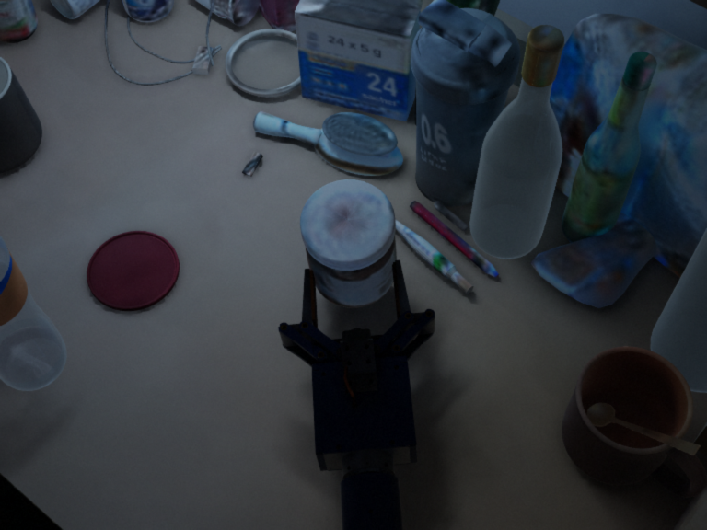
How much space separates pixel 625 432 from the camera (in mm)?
882

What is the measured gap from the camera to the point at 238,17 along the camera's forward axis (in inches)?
44.85

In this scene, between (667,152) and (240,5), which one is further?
(240,5)

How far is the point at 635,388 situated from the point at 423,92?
0.329 metres

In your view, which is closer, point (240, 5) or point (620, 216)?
point (620, 216)

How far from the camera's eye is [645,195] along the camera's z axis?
0.937 m

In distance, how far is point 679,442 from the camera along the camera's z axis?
77.3 centimetres

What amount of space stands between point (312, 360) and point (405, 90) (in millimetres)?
333

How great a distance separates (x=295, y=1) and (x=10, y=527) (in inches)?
28.76

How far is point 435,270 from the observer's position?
3.196 feet

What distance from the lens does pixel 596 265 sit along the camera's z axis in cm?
94.9

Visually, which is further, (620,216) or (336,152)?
(336,152)

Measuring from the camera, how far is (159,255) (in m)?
0.993

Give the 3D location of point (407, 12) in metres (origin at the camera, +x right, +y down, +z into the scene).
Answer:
(0.054, -0.255, 0.987)

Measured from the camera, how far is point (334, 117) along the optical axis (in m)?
1.036

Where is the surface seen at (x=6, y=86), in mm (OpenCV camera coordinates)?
(-350, -181, 987)

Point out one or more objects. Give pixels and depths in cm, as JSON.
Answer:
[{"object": "tall bottle", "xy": [522, 143], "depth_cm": 84.4}, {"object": "slim green bottle", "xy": [609, 176], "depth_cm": 88.5}, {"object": "spoon", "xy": [601, 416], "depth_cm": 87.9}, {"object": "white ring", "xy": [262, 62], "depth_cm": 113.1}, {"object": "red round coaster", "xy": [132, 278], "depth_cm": 97.9}]

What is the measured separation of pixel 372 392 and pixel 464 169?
0.887 ft
